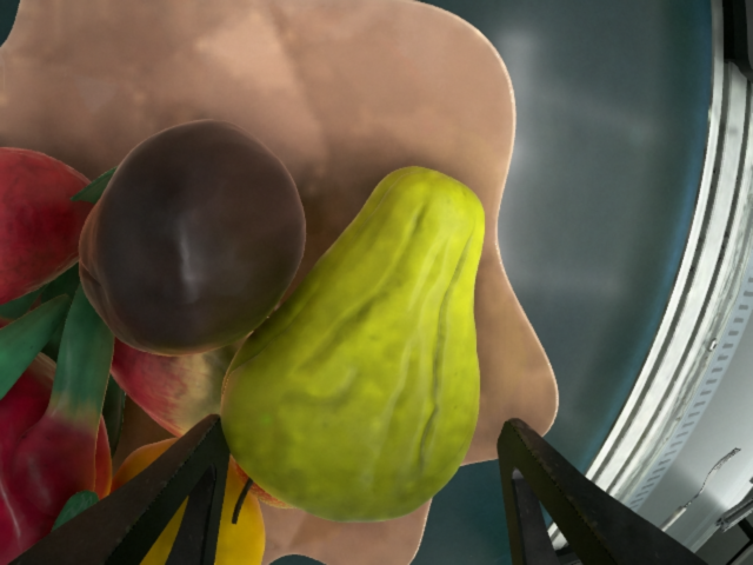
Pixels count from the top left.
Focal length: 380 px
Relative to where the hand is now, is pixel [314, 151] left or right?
left
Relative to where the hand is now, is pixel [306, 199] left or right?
left
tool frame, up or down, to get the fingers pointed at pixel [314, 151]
up
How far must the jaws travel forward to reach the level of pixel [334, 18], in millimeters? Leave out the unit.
19
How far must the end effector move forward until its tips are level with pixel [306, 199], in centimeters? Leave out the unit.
5
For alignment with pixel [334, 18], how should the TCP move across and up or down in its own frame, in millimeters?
left: 5, up: 101
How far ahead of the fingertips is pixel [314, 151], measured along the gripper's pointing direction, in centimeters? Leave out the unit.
4
